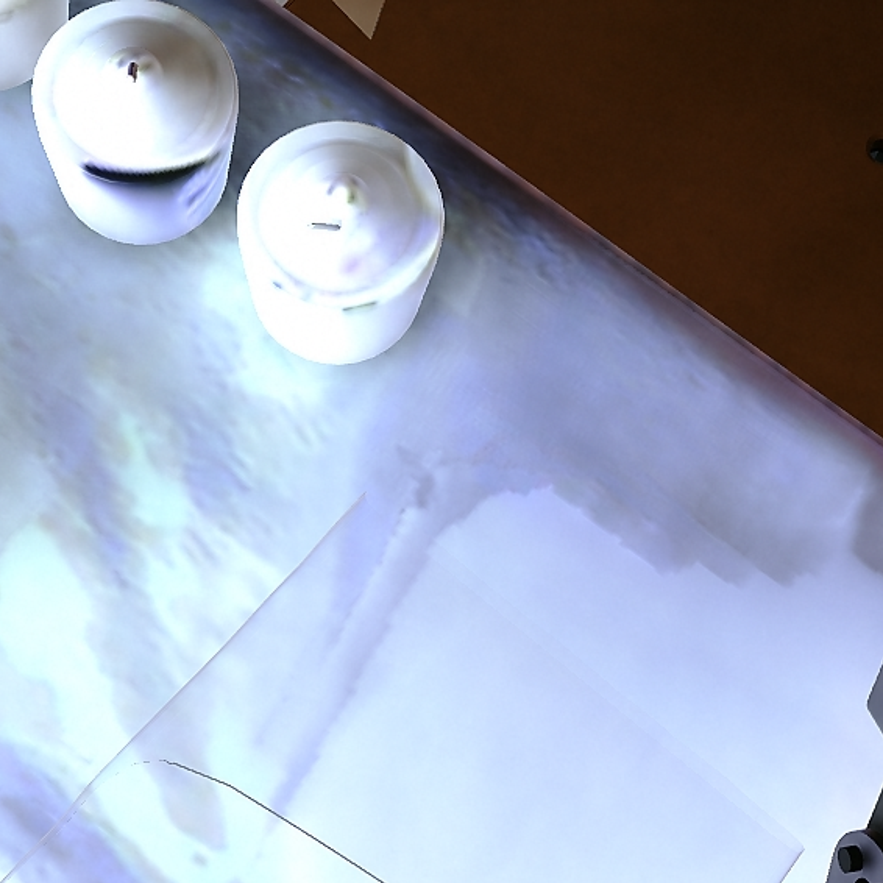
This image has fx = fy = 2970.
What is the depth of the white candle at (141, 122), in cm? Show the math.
Real size ≈ 3.8 cm
Edges: (36, 122), (236, 122)
Size in the image = 236 - 36 = 200 px
Depth = focal length × real size / size in the image = 2970 × 3.8 / 200 = 56.4 cm
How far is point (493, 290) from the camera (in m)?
0.599
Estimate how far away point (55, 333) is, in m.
0.591
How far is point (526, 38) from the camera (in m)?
1.050
